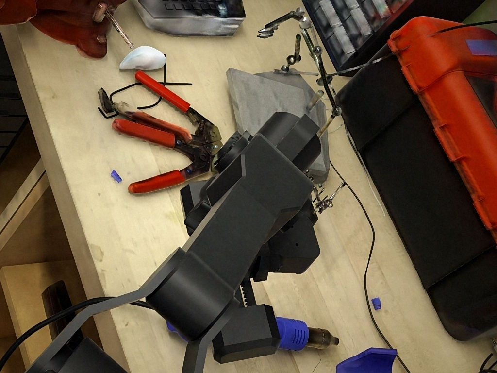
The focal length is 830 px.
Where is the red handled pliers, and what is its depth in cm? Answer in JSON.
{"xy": [198, 159], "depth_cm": 111.1}
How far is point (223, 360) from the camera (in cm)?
75.3
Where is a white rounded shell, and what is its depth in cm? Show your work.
Pixel: (142, 58)
Opposite edges: (142, 46), (142, 69)
Size in the image = 69 - 46 = 23 px
Physical size ≈ 3.3 cm
Distance = focal length · physical size / size in the image = 830 · 3.3 / 23 = 119.1 cm
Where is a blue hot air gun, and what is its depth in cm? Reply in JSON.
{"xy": [290, 339], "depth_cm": 100.0}
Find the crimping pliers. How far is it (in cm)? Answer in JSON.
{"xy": [206, 130], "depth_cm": 115.4}
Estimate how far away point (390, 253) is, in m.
1.253
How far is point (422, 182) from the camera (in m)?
1.247
